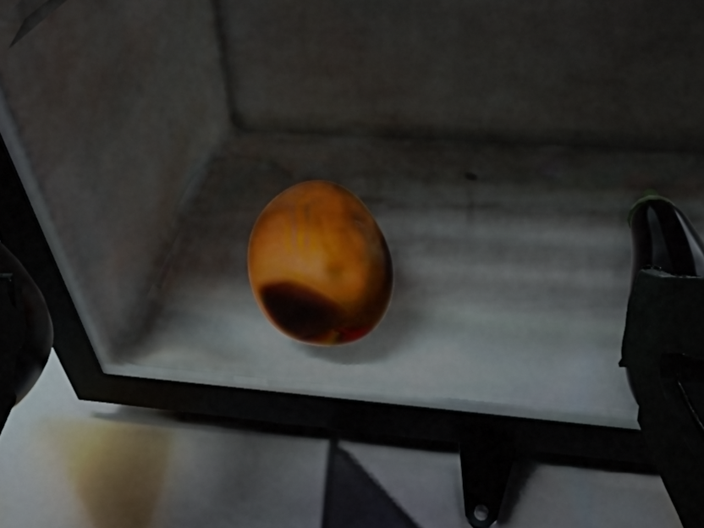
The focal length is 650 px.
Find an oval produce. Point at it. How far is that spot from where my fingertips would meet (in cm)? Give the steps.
Where the fingertips would meet: pixel (320, 315), depth ≈ 9.6 cm
Oval produce: pixel (319, 245), depth ≈ 29.9 cm
Forward = object depth - fingertip depth = 29.9 - 9.6 = 20.3 cm
Right of the fingertips ≈ 0.0 cm
Down from the fingertips ≈ -0.2 cm
Distance = sqrt(forward^2 + right^2 + down^2) = sqrt(20.3^2 + 0.0^2 + (-0.2)^2) = 20.3 cm
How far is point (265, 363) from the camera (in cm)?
32.7
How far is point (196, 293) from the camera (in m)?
0.365
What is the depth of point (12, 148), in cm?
24.5
